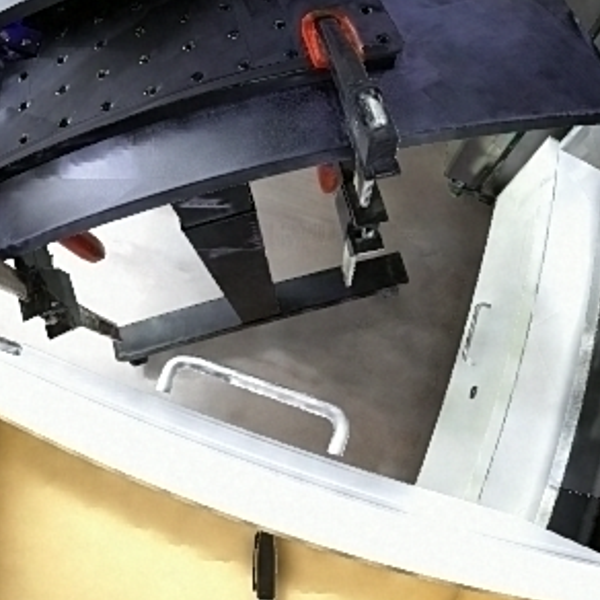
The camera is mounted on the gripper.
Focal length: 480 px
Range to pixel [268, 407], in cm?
97.1 centimetres

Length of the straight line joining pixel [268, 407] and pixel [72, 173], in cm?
79.5 centimetres

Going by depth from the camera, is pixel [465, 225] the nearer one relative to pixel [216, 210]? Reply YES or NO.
NO

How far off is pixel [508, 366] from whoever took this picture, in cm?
62.0 centimetres

